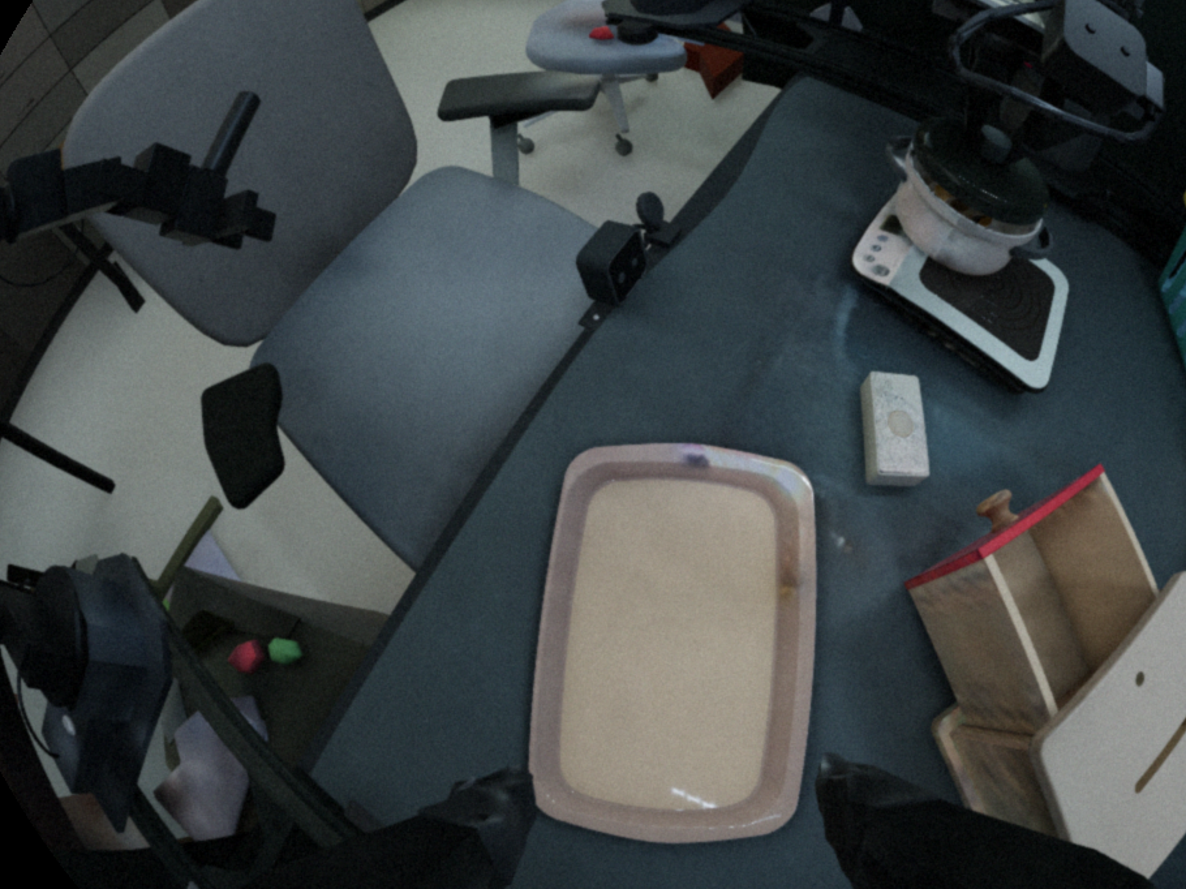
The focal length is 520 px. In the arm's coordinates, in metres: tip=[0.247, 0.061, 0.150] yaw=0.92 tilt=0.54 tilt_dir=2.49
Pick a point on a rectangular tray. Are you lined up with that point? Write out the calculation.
Rectangular tray: pixel (727, 641)
Spot straight below the gripper: (666, 694)
Error right in the image ≈ 0.035 m
Error up in the image ≈ 0.030 m
Image right, in the arm's axes = (cos(yaw), sin(yaw)) = (cos(0.92), sin(0.92)) = (0.606, 0.796)
Image up, in the arm's axes = (-sin(yaw), cos(yaw)) = (-0.796, 0.606)
Move = error right · image right + error up · image up = 0.035 · (0.606, 0.796) + 0.030 · (-0.796, 0.606) = (-0.003, 0.046) m
Target = tip + move = (0.247, 0.061) + (-0.003, 0.046) = (0.244, 0.107) m
Distance to move = √((-0.003)² + 0.046²) = 0.046 m
Lined up (within 0.02 m)? 0.046 ≥ 0.02, so no
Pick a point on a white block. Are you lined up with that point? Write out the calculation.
White block: pixel (881, 422)
Spot straight below the gripper: (666, 694)
Error right in the image ≈ 0.135 m
Error up in the image ≈ 0.156 m
Image right, in the arm's axes = (cos(yaw), sin(yaw)) = (cos(0.92), sin(0.92)) = (0.606, 0.796)
Image up, in the arm's axes = (-sin(yaw), cos(yaw)) = (-0.796, 0.606)
Move = error right · image right + error up · image up = 0.135 · (0.606, 0.796) + 0.156 · (-0.796, 0.606) = (-0.042, 0.202) m
Target = tip + move = (0.247, 0.061) + (-0.042, 0.202) = (0.205, 0.263) m
Distance to move = √((-0.042)² + 0.202²) = 0.206 m
Lined up (within 0.02 m)? 0.206 ≥ 0.02, so no
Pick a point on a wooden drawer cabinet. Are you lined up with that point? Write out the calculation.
Wooden drawer cabinet: pixel (1065, 640)
Spot straight below the gripper: (666, 694)
Error right in the image ≈ 0.264 m
Error up in the image ≈ 0.000 m
Image right, in the arm's axes = (cos(yaw), sin(yaw)) = (cos(0.92), sin(0.92)) = (0.606, 0.796)
Image up, in the arm's axes = (-sin(yaw), cos(yaw)) = (-0.796, 0.606)
Move = error right · image right + error up · image up = 0.264 · (0.606, 0.796) + 0.000 · (-0.796, 0.606) = (0.160, 0.210) m
Target = tip + move = (0.247, 0.061) + (0.160, 0.210) = (0.407, 0.271) m
Distance to move = √(0.160² + 0.210²) = 0.264 m
Lined up (within 0.02 m)? 0.264 ≥ 0.02, so no
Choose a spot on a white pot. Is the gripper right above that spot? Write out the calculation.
White pot: pixel (928, 226)
Spot straight below the gripper: (666, 694)
Error right in the image ≈ 0.189 m
Error up in the image ≈ 0.290 m
Image right, in the arm's axes = (cos(yaw), sin(yaw)) = (cos(0.92), sin(0.92)) = (0.606, 0.796)
Image up, in the arm's axes = (-sin(yaw), cos(yaw)) = (-0.796, 0.606)
Move = error right · image right + error up · image up = 0.189 · (0.606, 0.796) + 0.290 · (-0.796, 0.606) = (-0.116, 0.326) m
Target = tip + move = (0.247, 0.061) + (-0.116, 0.326) = (0.131, 0.387) m
Distance to move = √((-0.116)² + 0.326²) = 0.346 m
Lined up (within 0.02 m)? 0.346 ≥ 0.02, so no
